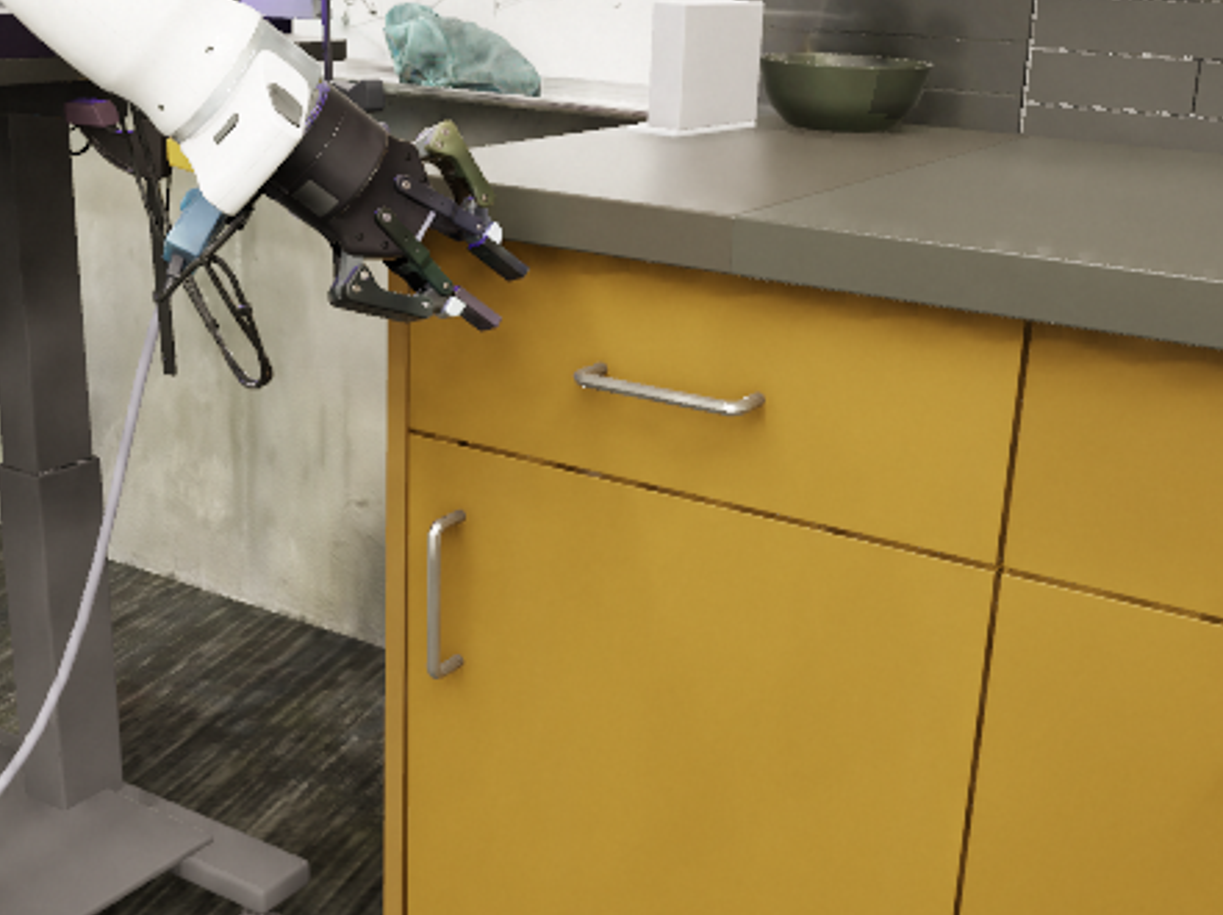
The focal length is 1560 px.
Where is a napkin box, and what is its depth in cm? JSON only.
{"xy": [697, 73], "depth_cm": 135.5}
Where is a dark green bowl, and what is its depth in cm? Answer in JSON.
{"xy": [794, 81], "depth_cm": 141.0}
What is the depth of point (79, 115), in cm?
118.6
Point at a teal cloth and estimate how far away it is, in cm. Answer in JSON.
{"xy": [434, 45], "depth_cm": 189.7}
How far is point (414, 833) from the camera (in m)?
1.283
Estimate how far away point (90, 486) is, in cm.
155.4
